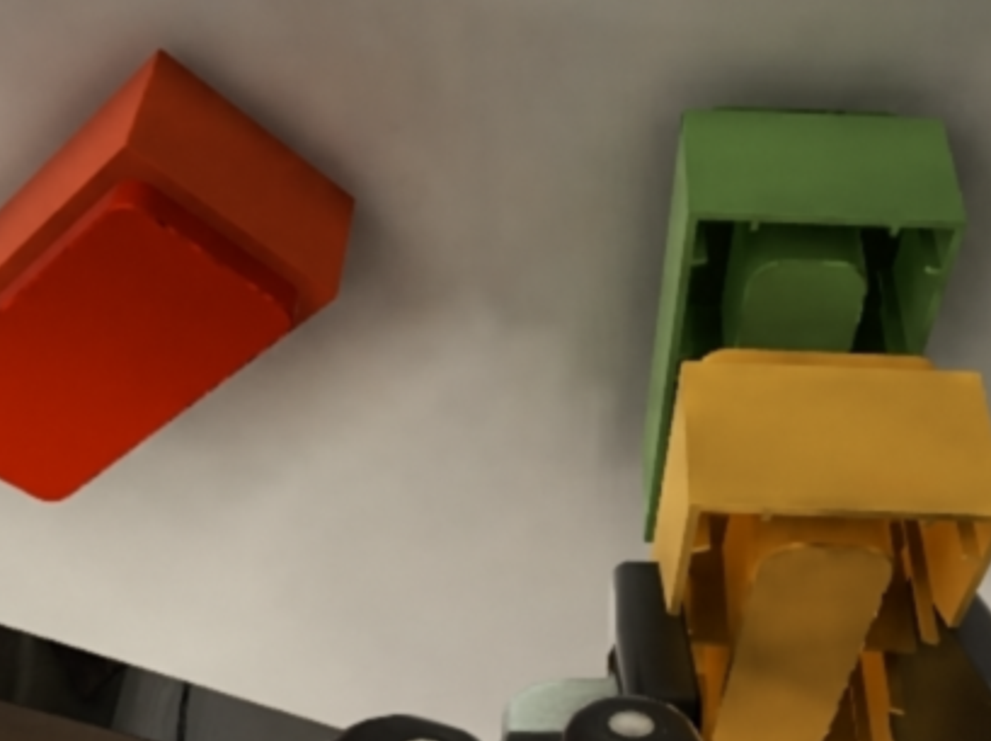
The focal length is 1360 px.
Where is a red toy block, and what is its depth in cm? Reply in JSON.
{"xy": [8, 347], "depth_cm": 17.4}
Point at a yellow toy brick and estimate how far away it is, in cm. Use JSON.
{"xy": [752, 538], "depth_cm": 14.5}
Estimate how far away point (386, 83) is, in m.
0.17
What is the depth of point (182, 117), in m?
0.16
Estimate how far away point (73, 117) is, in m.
0.17
